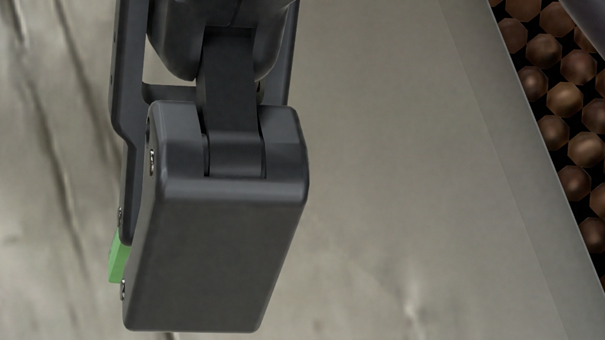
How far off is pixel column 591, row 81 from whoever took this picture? About 90.1 cm
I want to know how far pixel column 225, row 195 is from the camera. About 31.0 cm
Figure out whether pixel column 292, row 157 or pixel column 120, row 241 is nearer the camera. Pixel column 292, row 157
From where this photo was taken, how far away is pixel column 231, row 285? About 33.7 cm
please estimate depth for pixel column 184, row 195 About 30.8 cm
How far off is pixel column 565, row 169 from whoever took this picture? About 87.1 cm
